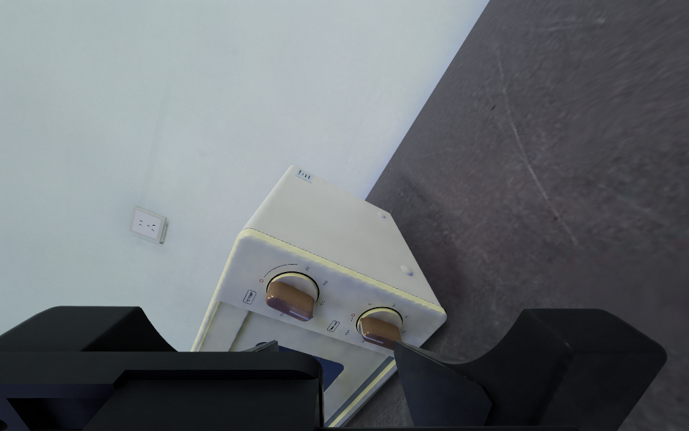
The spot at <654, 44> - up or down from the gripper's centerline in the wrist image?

up

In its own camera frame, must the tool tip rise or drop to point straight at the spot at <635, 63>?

up

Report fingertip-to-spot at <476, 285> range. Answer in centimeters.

14.2

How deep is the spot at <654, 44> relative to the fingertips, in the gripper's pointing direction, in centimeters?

8.4

